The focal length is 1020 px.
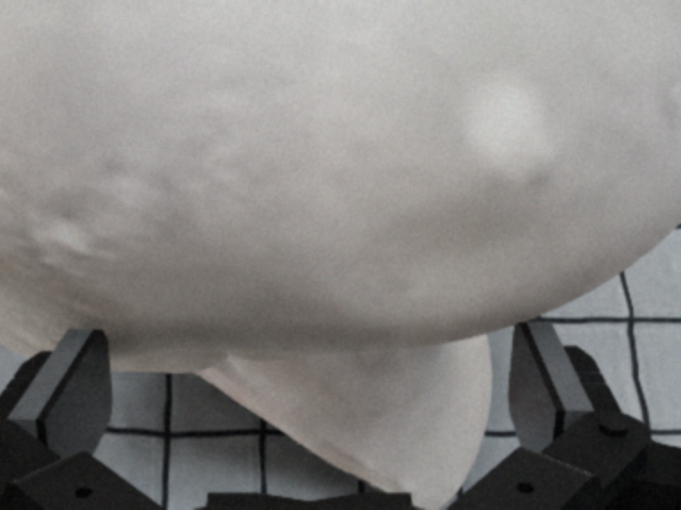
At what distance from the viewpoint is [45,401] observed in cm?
17.8

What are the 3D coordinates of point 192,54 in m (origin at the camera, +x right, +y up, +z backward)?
(-0.021, 0.028, -0.144)

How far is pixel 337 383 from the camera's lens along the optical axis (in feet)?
0.977

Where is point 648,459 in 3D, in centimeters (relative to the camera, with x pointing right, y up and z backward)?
(5.1, -3.4, -17.2)

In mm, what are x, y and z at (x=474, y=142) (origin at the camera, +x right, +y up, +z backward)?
(20, 17, -156)

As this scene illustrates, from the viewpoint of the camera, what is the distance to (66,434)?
18.4 cm

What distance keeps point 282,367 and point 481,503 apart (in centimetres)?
14.7

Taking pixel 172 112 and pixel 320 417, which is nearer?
pixel 172 112

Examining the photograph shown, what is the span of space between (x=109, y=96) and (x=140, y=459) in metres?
0.272

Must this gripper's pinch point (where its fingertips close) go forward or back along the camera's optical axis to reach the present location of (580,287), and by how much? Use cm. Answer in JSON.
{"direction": "back", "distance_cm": 2.1}

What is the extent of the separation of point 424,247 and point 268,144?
35 mm

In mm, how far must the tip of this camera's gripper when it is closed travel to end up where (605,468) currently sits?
78

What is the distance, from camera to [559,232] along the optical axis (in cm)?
17.7

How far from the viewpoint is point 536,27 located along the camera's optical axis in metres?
0.152

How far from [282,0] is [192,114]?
0.021 m

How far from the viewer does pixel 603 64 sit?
160 mm

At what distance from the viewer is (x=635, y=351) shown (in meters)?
0.424

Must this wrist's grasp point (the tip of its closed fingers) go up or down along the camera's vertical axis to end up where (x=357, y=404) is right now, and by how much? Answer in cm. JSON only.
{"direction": "down", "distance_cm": 2.7}

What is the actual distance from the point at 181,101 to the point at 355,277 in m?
0.046

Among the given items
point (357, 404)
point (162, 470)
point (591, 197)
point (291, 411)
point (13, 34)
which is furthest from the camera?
point (162, 470)

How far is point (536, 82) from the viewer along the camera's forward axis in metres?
0.155

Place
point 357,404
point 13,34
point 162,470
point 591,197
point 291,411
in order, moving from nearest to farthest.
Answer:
point 13,34
point 591,197
point 357,404
point 291,411
point 162,470

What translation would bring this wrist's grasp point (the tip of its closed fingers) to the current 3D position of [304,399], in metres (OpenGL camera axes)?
(-0.004, -0.025, -0.102)

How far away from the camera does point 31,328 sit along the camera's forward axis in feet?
0.704

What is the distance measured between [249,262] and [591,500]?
0.215 feet

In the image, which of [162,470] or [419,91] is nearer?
[419,91]

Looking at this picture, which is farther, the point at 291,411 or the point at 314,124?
the point at 291,411
